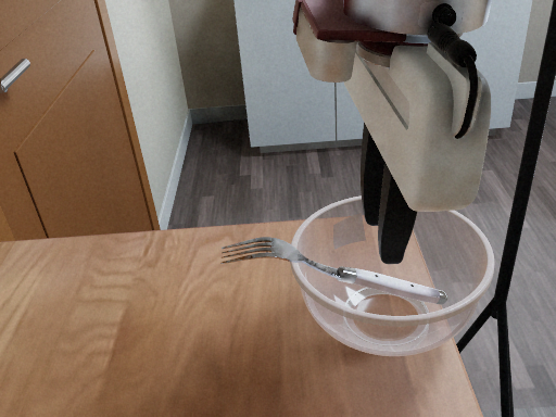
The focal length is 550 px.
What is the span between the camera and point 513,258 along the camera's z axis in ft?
3.056

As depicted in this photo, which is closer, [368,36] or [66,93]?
[368,36]

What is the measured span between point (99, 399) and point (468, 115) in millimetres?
358

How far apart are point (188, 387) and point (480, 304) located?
1470 mm

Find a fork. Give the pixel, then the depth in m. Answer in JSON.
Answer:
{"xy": [362, 278], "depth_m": 0.451}

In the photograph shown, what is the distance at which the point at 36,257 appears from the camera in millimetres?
609

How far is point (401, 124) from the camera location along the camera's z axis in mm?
315

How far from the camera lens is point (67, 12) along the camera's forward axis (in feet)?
4.348

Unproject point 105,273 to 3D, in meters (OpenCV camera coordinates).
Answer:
(-0.180, 0.068, 0.578)

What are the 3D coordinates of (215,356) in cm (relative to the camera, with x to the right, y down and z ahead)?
(-5.4, 12.7, 47.4)

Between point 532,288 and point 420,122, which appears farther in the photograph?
point 532,288

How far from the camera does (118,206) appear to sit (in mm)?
1592

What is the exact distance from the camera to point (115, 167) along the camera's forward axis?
1588 millimetres

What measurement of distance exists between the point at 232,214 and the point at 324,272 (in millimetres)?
1808

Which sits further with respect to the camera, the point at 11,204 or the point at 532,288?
the point at 532,288

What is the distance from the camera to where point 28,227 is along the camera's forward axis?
105.0cm

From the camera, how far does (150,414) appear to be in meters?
0.432

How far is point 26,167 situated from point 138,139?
81.1 centimetres
